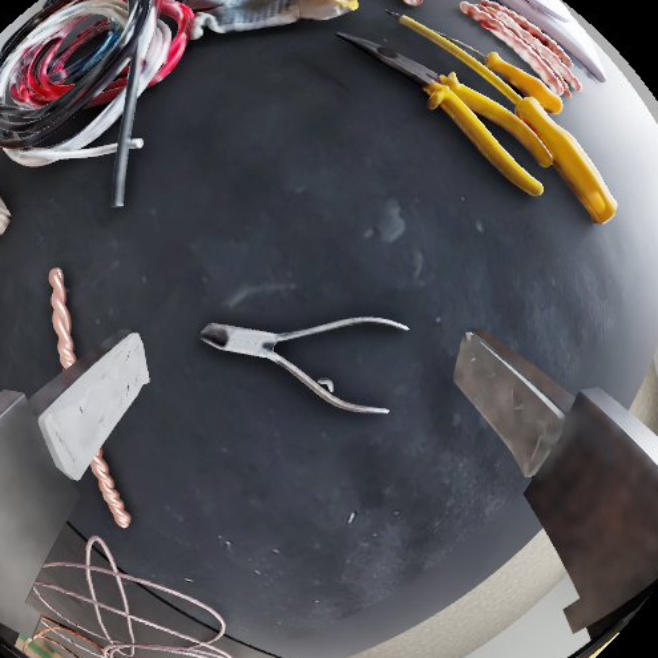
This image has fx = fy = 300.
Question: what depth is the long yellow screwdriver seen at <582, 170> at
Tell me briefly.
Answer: 5.6 inches from the camera.

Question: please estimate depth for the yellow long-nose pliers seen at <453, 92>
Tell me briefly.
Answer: Depth: 5.7 inches.

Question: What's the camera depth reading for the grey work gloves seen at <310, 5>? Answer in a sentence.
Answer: The grey work gloves seen at <310, 5> sit about 4.8 inches away.

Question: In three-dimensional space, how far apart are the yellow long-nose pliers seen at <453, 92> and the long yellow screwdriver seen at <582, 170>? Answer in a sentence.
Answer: They're about 4.3 inches apart.

